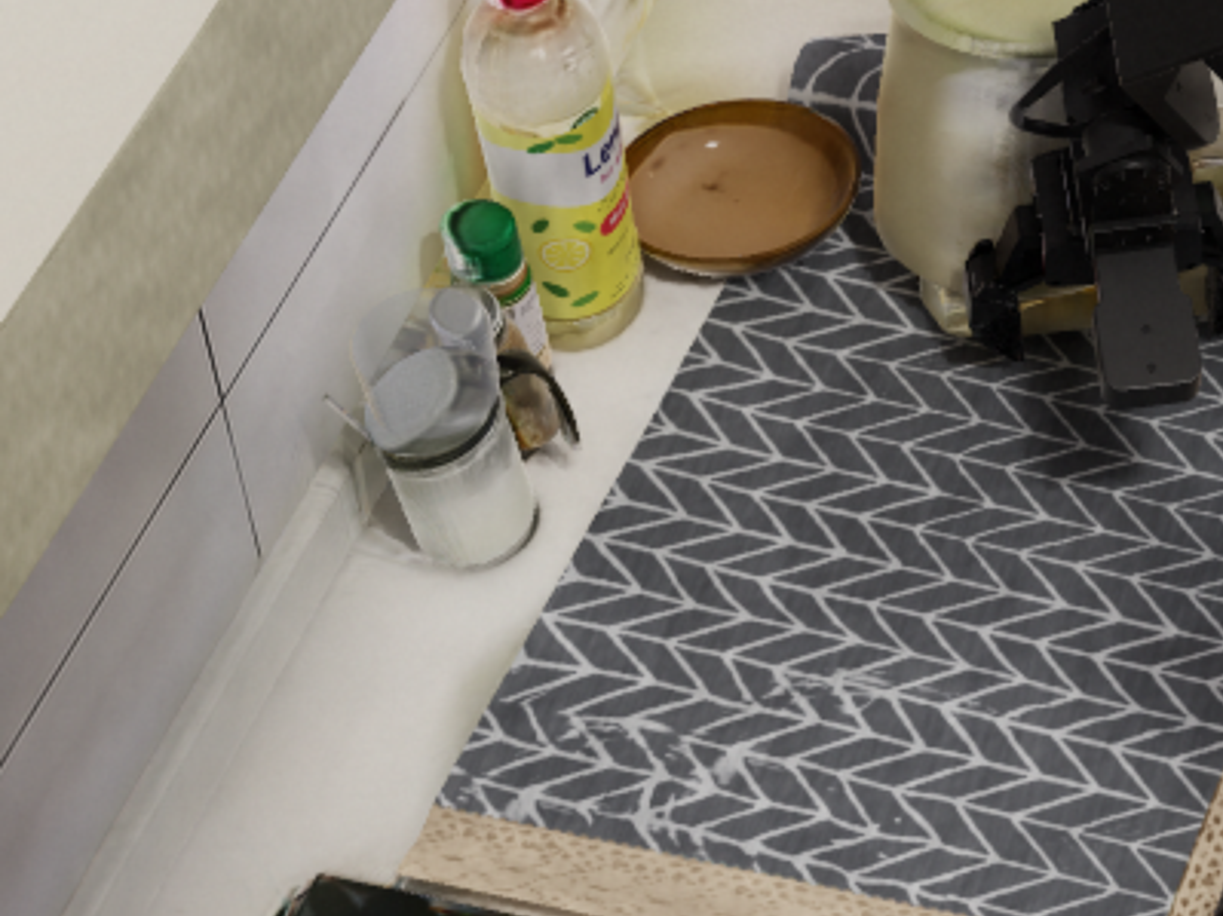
Query: For a two-finger grasp, how wide is the upturned clear plastic cup at <412, 359>?
Result: approximately 0.07 m
Query: How far apart, point to point, are the glass jar at <452, 507> and the upturned clear plastic cup at <412, 359>?
Result: approximately 0.08 m
Query: How far from the brown shallow bowl at <761, 176> is the yellow dish soap bottle at <568, 145>?
Result: approximately 0.21 m
